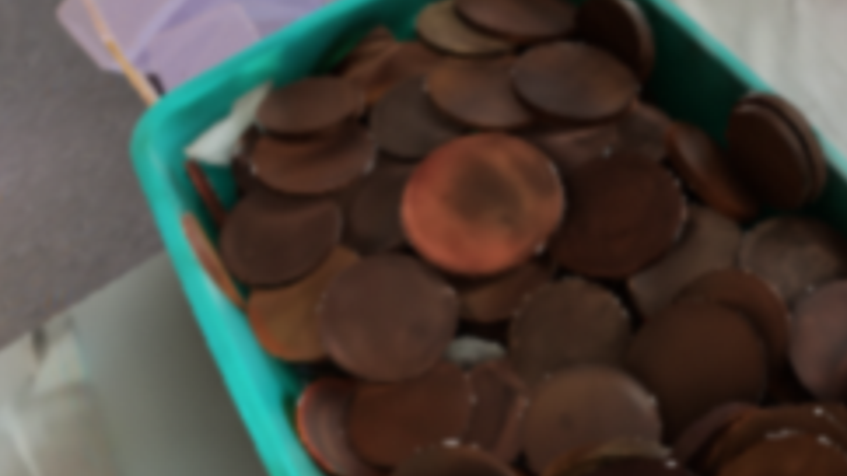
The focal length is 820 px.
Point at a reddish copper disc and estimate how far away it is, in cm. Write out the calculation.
Position in the image: (449, 208)
Endpoints: (403, 204), (559, 204)
Apparent size = 559 - 403 = 156 px
Physical size ≈ 9.3 cm
Depth = focal length · physical size / apparent size = 820 · 9.3 / 156 = 48.9 cm
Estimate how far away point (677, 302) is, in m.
0.420
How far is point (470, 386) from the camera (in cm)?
42.8
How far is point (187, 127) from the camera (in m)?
0.561
